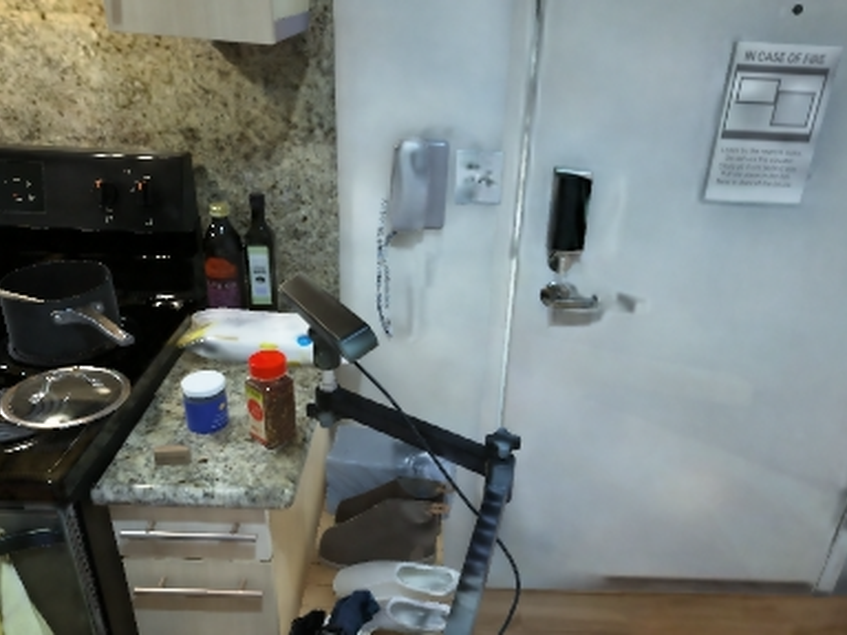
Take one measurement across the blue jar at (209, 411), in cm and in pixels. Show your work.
Real size ≈ 6.4 cm
Edges: (185, 414), (226, 410)
Size in the image = √((226 − 185)² + (414 − 410)²) = 41 px
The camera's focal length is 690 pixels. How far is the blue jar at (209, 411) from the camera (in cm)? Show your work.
Distance = focal length × real size ÷ size in the image = 690 × 6.4 ÷ 41 = 107.7 cm
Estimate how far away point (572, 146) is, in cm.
138.6
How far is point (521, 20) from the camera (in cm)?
128.3
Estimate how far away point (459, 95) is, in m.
1.347
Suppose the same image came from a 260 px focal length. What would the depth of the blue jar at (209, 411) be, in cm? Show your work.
Distance = focal length × real size ÷ size in the image = 260 × 6.4 ÷ 41 = 40.6 cm
